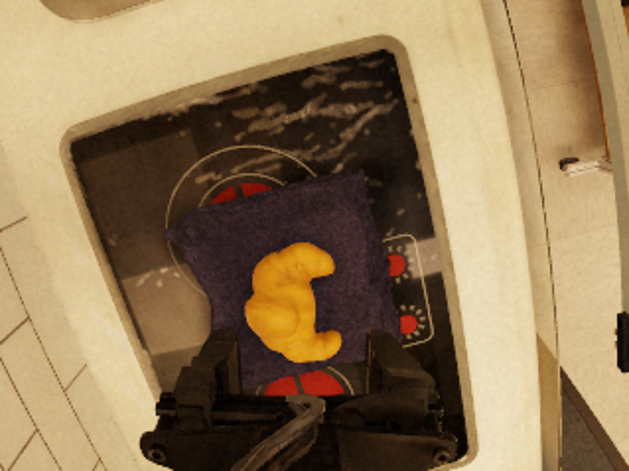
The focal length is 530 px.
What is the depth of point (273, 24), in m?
0.25
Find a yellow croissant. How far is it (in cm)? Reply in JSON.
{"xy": [284, 324], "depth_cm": 24.9}
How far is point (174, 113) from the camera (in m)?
0.26
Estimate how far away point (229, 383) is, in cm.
19.1
